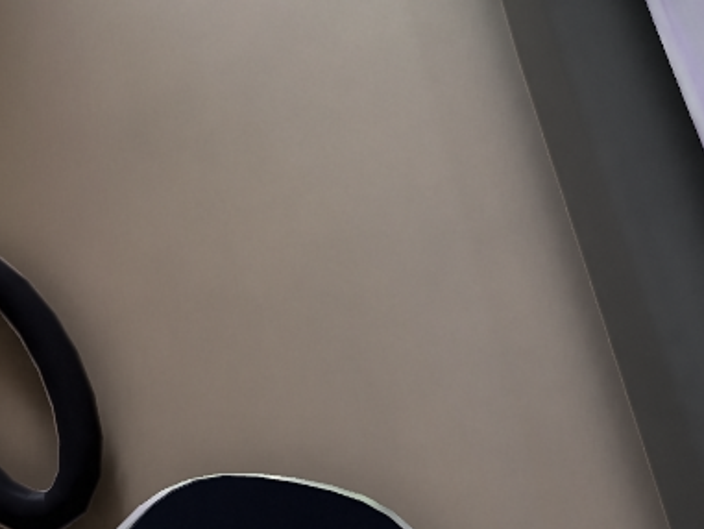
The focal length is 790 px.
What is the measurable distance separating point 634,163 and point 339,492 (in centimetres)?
7.2

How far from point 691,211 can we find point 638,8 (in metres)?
0.038

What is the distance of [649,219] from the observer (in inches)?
5.10

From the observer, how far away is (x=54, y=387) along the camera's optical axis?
0.137 metres

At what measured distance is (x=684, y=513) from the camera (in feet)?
0.405

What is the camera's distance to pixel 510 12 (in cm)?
16.0

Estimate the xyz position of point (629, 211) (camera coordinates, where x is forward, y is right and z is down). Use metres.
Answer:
(0.131, 0.044, -0.008)

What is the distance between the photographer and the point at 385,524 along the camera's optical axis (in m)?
0.106

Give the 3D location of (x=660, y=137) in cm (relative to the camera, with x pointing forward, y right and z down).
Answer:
(13.4, 5.0, -2.0)

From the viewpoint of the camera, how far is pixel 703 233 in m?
0.128

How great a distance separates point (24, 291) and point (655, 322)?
0.109 m

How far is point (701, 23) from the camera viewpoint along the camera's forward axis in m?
0.121

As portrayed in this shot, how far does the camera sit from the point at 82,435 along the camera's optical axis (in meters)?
0.134

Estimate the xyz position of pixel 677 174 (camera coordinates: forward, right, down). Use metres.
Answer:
(0.131, 0.052, -0.014)

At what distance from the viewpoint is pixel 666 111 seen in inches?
5.32
